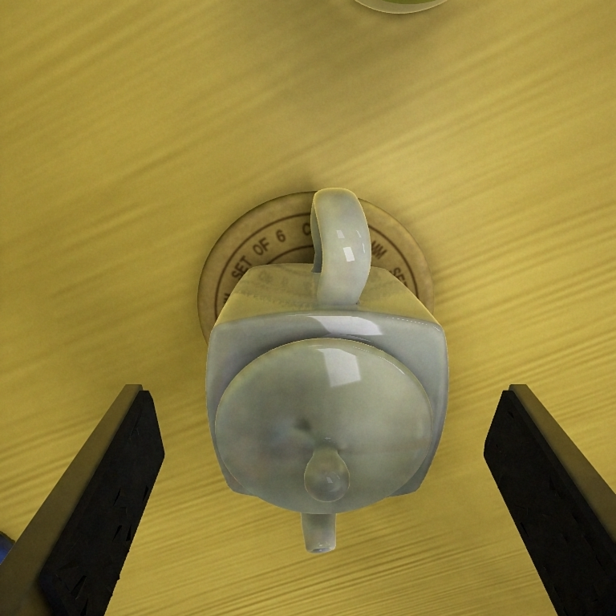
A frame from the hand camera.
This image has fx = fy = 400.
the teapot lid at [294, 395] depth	0.094 m.
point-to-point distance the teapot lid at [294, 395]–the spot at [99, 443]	0.042 m.
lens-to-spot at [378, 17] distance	0.130 m.
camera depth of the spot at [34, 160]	0.147 m.
